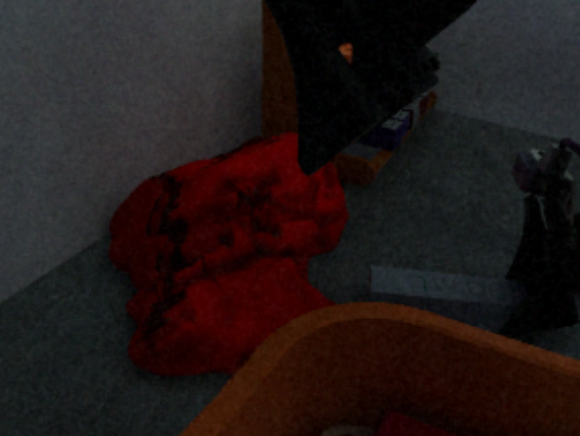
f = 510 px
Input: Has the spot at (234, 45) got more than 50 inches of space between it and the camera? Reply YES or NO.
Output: NO.
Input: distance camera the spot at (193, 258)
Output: Its depth is about 19.3 inches.
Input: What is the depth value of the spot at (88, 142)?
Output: About 22.0 inches from the camera.
